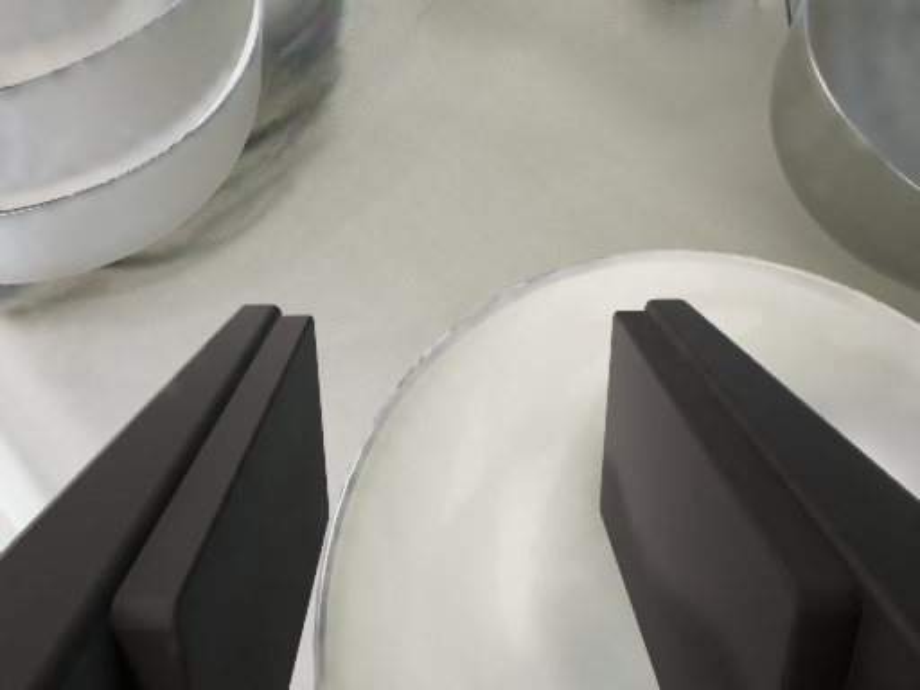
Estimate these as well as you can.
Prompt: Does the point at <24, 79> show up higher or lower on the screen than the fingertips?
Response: higher

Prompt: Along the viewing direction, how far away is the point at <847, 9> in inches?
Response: 9.1

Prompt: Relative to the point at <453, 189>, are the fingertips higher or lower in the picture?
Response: lower

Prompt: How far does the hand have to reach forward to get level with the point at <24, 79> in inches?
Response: 2.5

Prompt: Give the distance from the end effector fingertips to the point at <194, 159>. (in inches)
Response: 4.3

